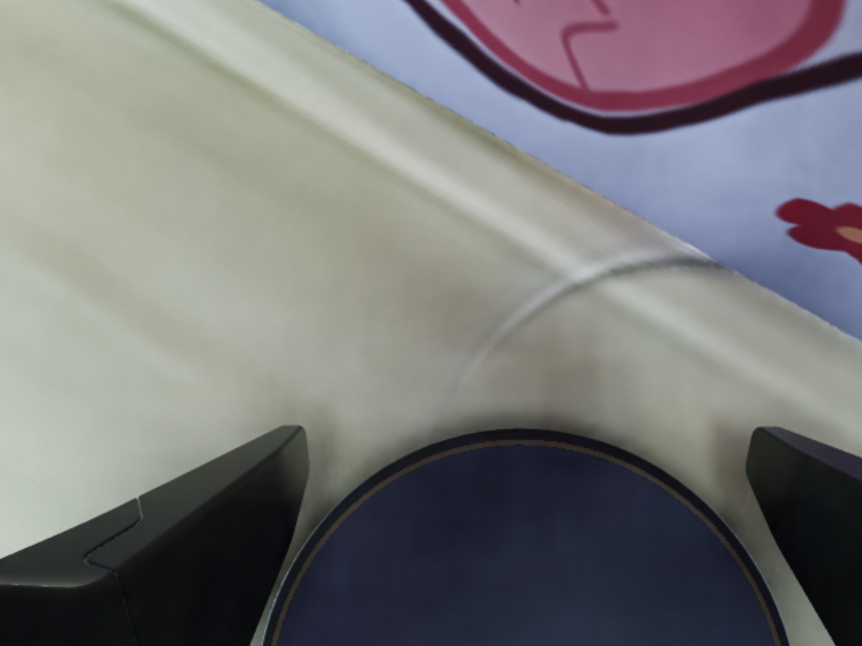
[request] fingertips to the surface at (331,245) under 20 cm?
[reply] yes
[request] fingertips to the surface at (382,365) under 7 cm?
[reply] yes
